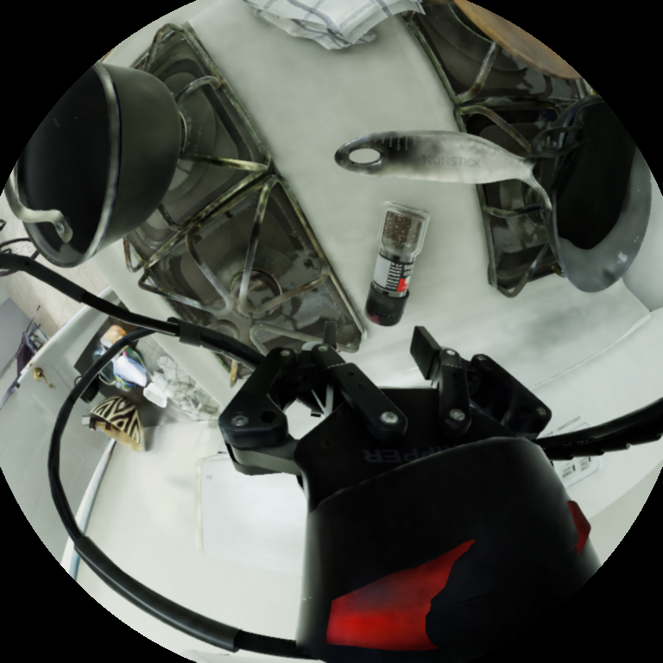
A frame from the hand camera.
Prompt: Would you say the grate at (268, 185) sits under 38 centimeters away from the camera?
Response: Yep

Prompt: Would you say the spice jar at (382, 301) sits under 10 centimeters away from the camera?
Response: Nope

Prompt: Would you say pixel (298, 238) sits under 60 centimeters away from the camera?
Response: Yep

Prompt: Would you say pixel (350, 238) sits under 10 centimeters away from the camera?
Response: Nope

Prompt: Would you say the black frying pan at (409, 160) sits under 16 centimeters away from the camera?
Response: Yep

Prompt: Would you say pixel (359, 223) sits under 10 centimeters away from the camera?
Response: Nope

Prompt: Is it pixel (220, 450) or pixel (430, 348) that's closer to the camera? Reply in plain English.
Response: That's pixel (430, 348).

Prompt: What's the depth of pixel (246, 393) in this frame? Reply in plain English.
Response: 8.6 centimeters or so.

